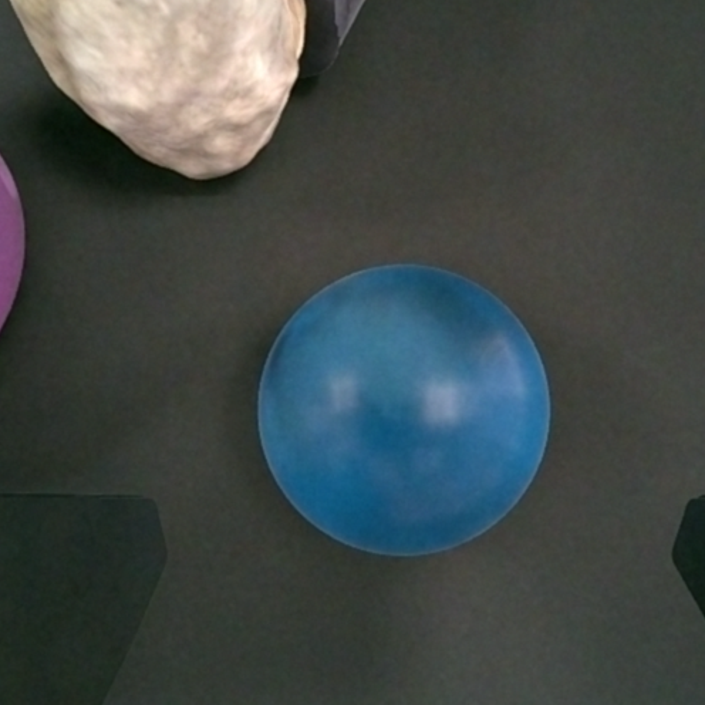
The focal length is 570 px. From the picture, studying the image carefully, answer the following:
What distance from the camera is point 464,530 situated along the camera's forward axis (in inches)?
4.18

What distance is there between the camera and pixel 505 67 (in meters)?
0.176

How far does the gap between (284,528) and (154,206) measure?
101 millimetres

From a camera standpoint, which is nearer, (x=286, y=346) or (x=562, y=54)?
(x=286, y=346)

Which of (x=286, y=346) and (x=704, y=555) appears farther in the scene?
(x=286, y=346)

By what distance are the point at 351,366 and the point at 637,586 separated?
0.103 metres

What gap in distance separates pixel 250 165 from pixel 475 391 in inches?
4.39

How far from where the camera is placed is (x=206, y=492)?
155 millimetres

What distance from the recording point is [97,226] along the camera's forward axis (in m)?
0.172

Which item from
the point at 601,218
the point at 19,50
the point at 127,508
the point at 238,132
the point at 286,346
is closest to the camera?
the point at 127,508

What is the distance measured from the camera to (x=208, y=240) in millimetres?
170

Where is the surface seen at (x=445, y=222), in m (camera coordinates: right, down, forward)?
(0.027, -0.038, 0.167)

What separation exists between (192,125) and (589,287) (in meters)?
0.113

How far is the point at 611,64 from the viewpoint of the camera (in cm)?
17.4

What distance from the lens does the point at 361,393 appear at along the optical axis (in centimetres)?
9.8

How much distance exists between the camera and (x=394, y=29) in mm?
181

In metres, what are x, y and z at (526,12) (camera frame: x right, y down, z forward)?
(0.056, -0.109, 0.180)

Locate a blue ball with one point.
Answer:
(424, 385)
